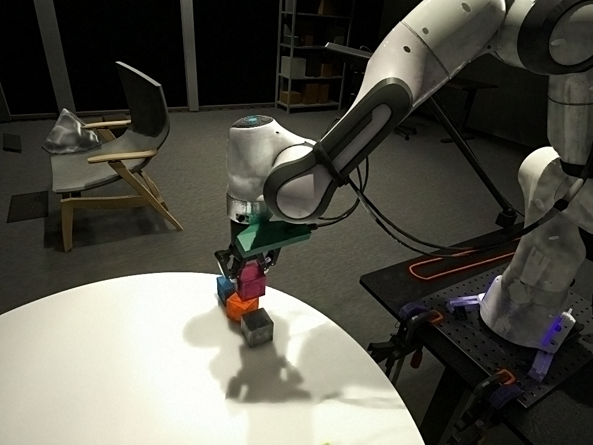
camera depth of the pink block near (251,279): 0.7 meters
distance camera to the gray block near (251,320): 0.8 meters
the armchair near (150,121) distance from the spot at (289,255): 1.3 meters
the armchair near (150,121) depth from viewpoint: 2.4 meters
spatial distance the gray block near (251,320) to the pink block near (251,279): 0.1 meters
